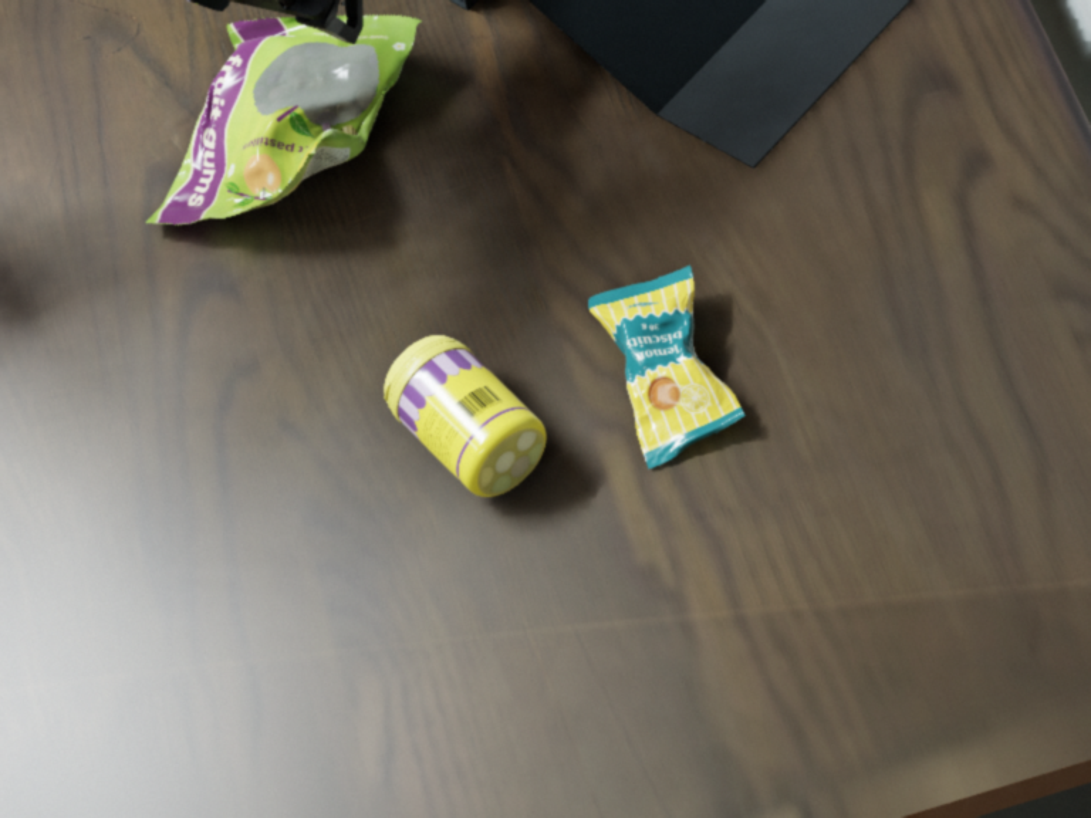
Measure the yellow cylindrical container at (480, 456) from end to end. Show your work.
True span ≈ 10.3 cm
Endpoints: (402, 353), (526, 477)
Apparent span = sqrt((526 - 402)^2 + (477 - 353)^2) = 175 px
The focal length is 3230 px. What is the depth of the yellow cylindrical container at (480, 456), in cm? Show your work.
Distance from the camera = focal length * true span / apparent span = 3230 * 10.3 / 175 = 190.1 cm
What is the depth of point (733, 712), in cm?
179.2
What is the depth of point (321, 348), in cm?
197.9
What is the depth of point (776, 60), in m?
2.050
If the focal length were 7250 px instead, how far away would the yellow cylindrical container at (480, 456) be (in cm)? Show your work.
Distance from the camera = focal length * true span / apparent span = 7250 * 10.3 / 175 = 426.7 cm
